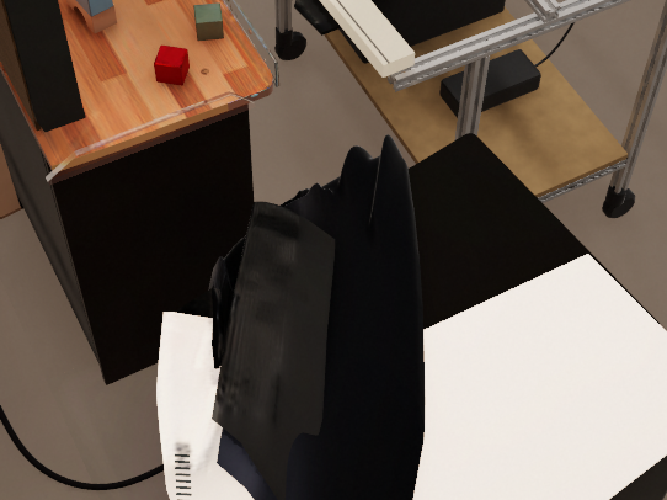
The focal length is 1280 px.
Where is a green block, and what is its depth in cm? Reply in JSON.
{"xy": [209, 31], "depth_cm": 141.1}
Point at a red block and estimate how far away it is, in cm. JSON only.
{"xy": [170, 64], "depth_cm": 135.9}
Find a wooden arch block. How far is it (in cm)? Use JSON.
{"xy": [106, 20], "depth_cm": 141.6}
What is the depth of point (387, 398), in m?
1.193
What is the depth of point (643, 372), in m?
1.251
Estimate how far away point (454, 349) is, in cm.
125.6
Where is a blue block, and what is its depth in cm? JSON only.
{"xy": [99, 1], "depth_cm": 138.5}
